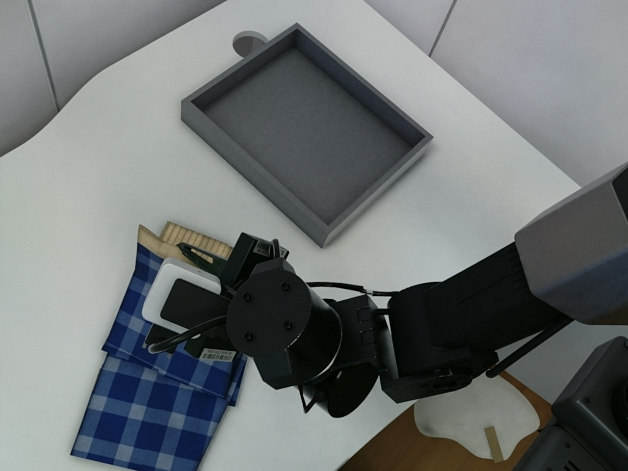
the box at <350, 144> range from camera = 33.4 inches
front-most of pixel <515, 374>, pixel <593, 280> = pixel <593, 280>
pixel <364, 257> distance from lens = 30.8 inches
further back: pixel <222, 283> or pixel <120, 382> = pixel <120, 382>
pixel <606, 87> observed depth = 33.2 inches
